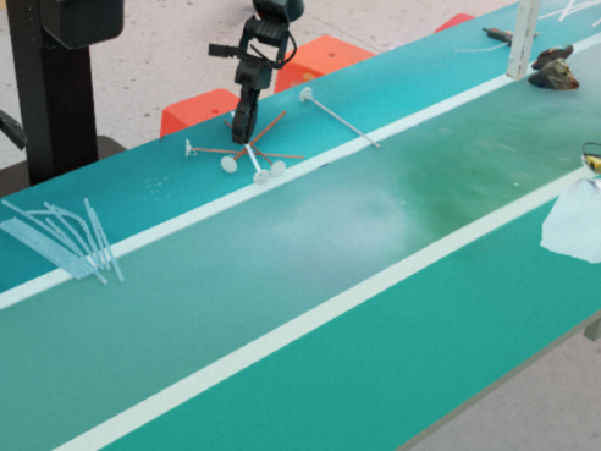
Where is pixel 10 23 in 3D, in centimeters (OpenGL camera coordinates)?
(-78.5, 54.5, -274.5)

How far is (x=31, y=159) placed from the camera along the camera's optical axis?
9.773 feet

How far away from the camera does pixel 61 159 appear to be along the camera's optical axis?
9.433ft

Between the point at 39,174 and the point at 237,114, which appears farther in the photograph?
the point at 39,174

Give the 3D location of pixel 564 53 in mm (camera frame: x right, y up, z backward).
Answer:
(738, 480, -2876)

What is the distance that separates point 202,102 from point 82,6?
805 mm

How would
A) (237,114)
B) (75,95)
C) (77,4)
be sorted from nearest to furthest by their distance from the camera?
(237,114) < (77,4) < (75,95)

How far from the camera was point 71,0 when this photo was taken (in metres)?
2.43

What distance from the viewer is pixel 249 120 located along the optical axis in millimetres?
2325

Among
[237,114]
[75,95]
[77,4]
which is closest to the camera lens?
[237,114]

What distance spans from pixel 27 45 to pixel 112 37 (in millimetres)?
287

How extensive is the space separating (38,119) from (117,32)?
1.376ft

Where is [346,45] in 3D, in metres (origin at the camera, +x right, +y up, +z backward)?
(0.161, 0.635, -3.624)

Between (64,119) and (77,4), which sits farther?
(64,119)

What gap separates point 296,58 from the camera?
3526 mm

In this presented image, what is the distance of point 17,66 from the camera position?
2811mm

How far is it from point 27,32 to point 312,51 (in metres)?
1.17

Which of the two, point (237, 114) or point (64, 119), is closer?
point (237, 114)

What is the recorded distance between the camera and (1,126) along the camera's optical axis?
2144 millimetres

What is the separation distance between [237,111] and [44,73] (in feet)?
2.31

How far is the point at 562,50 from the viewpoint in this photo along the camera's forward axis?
2.84 meters

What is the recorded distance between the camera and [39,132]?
2.87 metres

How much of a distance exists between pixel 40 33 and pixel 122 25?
211mm
